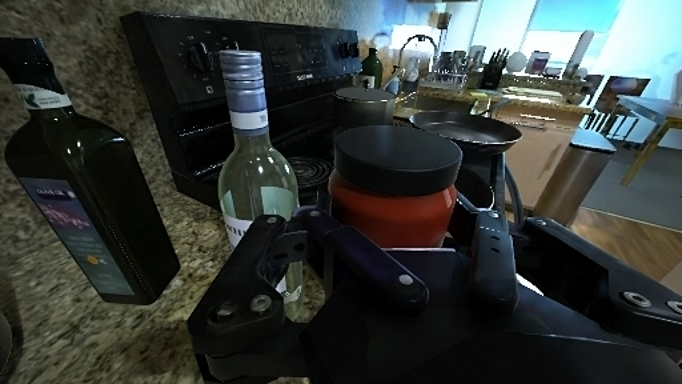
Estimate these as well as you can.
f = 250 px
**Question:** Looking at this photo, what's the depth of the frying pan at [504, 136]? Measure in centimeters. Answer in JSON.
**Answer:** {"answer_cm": 78.9}

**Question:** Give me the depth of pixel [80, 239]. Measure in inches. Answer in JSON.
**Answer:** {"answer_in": 10.9}

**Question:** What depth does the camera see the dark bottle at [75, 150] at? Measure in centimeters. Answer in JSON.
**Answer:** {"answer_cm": 23.4}

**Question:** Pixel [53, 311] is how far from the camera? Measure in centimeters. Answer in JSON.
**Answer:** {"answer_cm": 32.9}

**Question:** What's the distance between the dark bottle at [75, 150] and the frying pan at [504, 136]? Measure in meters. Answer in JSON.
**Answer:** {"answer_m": 0.944}

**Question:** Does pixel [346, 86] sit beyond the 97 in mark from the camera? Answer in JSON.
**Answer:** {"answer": false}

